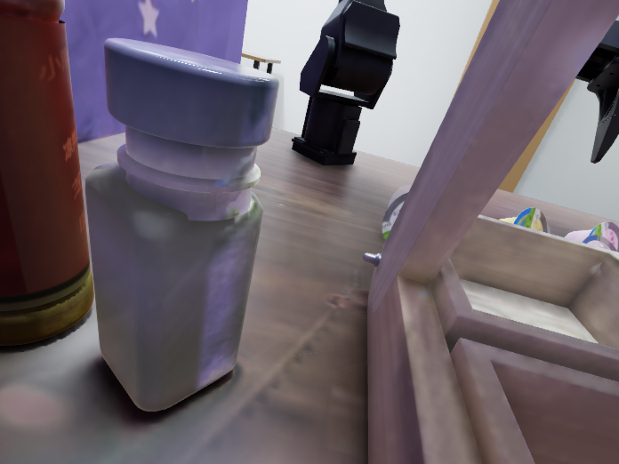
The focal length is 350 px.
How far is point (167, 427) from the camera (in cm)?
11.6
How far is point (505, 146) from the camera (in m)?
0.103
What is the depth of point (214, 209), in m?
0.087
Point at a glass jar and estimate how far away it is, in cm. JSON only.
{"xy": [173, 230], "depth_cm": 8.3}
